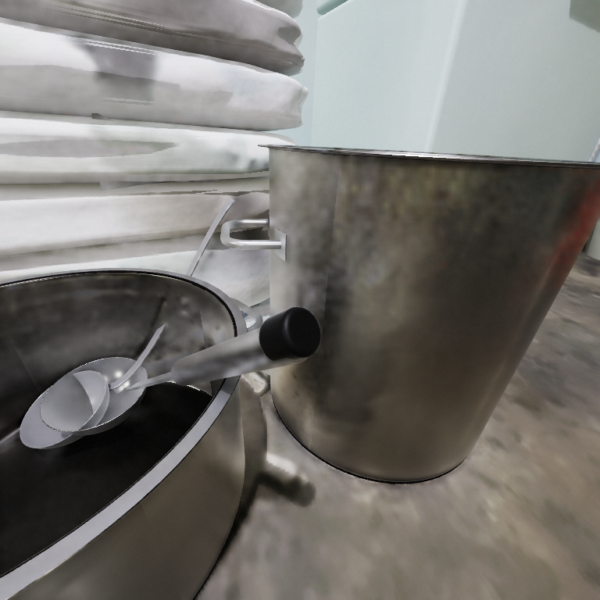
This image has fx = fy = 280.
From the camera, how far is the long steel ladle at 101,397? Tell me briefly. Depth: 0.467 metres.
Is point 301,272 nearer to the camera than the steel pot at 405,253, or the other way round? Answer in a sentence. The steel pot at 405,253 is in front.
Depth order question: does point 98,285 come after point 446,116 going away from the camera? Write 1 for yes and 0 for no. 0
